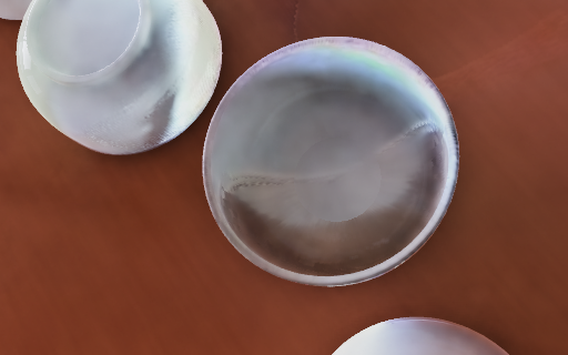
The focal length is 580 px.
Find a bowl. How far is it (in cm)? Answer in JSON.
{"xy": [341, 208], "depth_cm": 29.3}
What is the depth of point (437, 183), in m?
0.27
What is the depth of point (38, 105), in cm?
30.9
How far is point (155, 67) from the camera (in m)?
0.29
